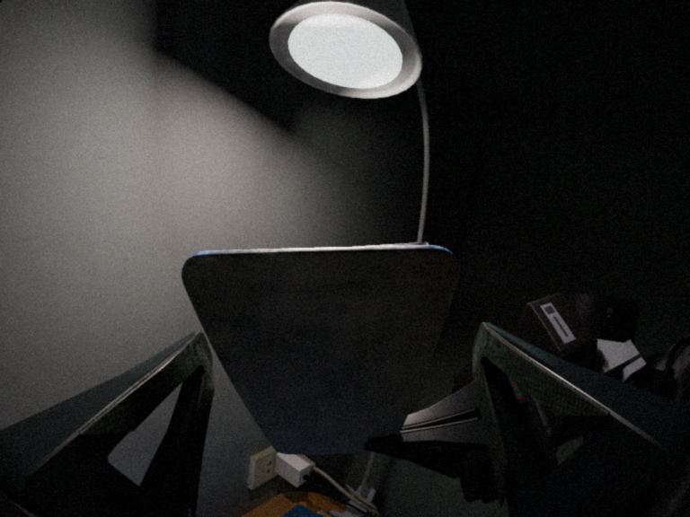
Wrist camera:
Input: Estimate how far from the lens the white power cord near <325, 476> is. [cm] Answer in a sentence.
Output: Measured from the camera, the white power cord near <325, 476> is 33.7cm away.
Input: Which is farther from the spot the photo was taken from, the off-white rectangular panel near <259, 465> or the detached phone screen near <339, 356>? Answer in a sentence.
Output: Of the off-white rectangular panel near <259, 465> and the detached phone screen near <339, 356>, the more remote from the camera is the off-white rectangular panel.
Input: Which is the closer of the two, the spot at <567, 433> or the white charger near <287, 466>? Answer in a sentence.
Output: Between the spot at <567, 433> and the white charger near <287, 466>, the one more in the foreground is the spot at <567, 433>.
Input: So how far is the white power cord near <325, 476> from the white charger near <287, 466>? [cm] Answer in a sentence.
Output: The white power cord near <325, 476> and the white charger near <287, 466> sit about 5.8cm from each other.
